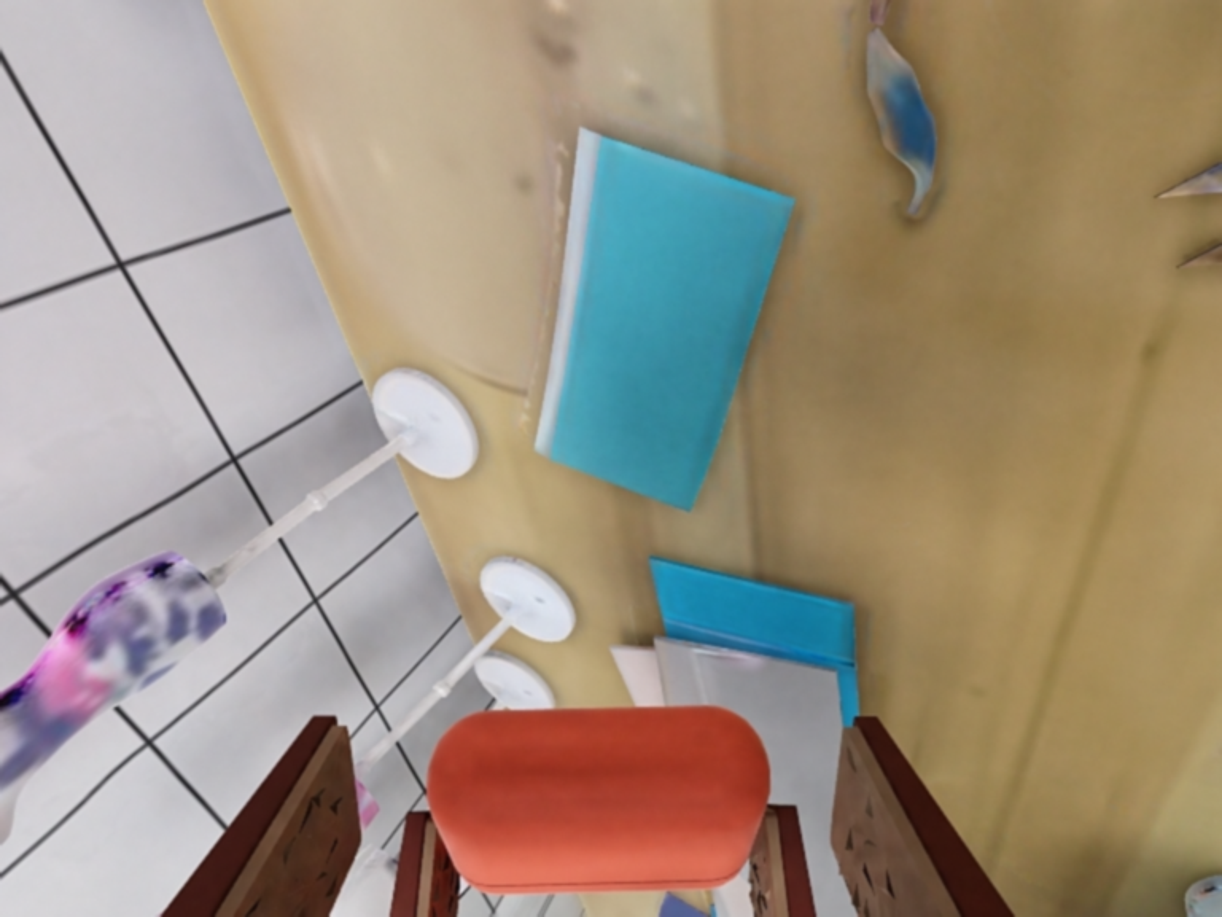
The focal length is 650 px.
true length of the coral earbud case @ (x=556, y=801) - 2.1 in
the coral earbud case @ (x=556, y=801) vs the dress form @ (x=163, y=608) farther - The dress form
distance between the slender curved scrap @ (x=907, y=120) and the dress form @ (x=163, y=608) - 10.4 in
